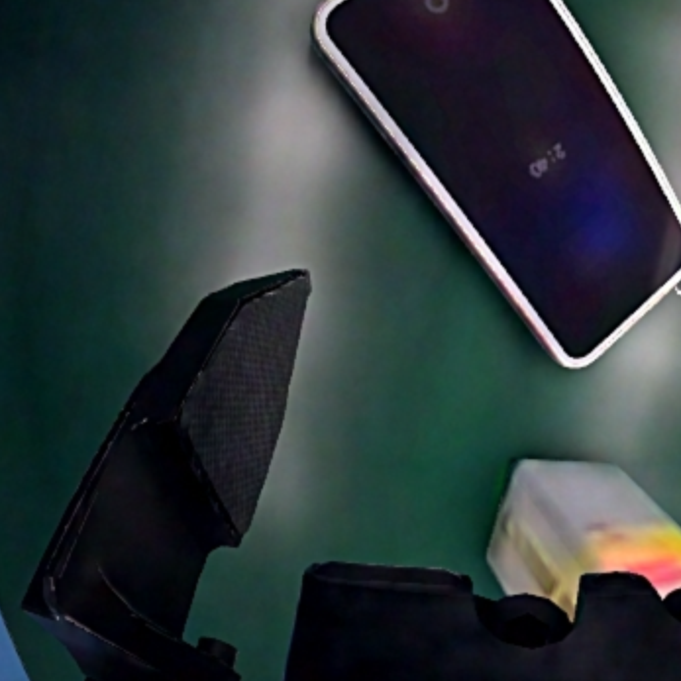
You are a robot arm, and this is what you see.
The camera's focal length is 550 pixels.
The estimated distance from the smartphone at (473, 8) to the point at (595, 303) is 4 in.
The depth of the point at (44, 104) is 6 in.
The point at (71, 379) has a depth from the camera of 7 in.
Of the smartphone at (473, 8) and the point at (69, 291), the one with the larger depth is the point at (69, 291).
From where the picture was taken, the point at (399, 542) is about 9 in away.
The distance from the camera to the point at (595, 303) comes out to 7 in.
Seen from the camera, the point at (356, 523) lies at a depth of 8 in.
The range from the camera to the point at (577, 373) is 8 in.
